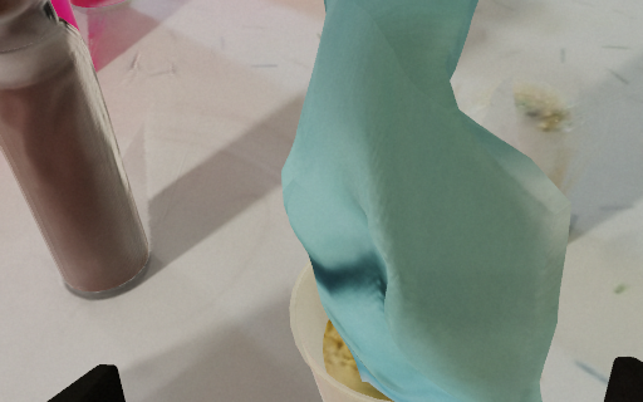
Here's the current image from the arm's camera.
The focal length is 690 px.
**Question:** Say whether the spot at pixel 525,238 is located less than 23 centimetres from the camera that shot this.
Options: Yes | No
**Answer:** Yes

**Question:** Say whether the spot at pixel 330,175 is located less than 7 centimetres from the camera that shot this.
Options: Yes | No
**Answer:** No

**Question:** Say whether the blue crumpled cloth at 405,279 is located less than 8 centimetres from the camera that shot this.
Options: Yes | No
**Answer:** No

